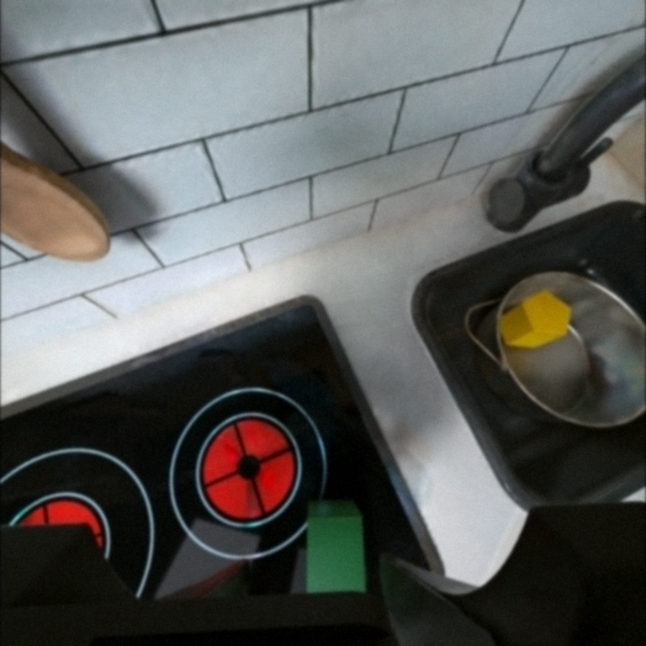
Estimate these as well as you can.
- the yellow pentagonal block at (549, 312) from gripper fingertips: 0.249 metres
- the tap lever from gripper fingertips: 0.304 metres
- the wooden spoon from gripper fingertips: 0.176 metres
- the tap spout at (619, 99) from gripper fingertips: 0.275 metres
- the green block at (346, 548) from gripper fingertips: 0.017 metres
- point (202, 559) from gripper fingertips: 0.079 metres
- point (428, 32) left-right relation to gripper: right
- pre-approach end effector alignment for point (252, 69): 0.022 metres to the left and 0.196 metres up
